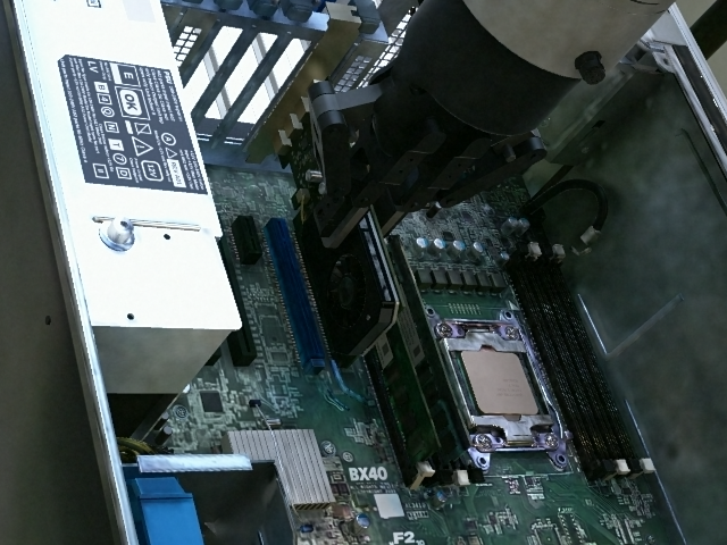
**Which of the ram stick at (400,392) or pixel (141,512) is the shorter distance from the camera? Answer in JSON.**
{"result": "pixel (141,512)"}

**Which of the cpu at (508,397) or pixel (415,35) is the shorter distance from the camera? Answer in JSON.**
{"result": "pixel (415,35)"}

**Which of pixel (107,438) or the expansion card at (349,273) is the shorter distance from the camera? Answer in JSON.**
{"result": "pixel (107,438)"}

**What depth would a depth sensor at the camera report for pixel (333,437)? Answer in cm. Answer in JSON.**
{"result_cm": 70.2}

